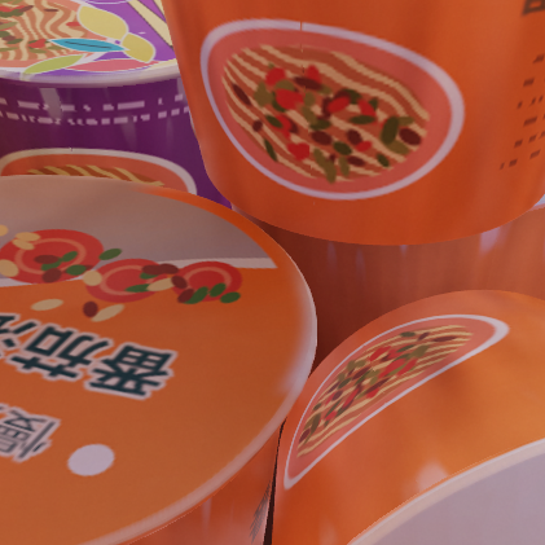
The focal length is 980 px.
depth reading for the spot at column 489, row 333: 20.1 cm
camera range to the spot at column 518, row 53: 20.5 cm
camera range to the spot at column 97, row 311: 22.1 cm
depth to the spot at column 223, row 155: 24.6 cm
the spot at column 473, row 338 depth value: 20.1 cm
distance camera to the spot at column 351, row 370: 22.2 cm
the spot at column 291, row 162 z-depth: 22.8 cm
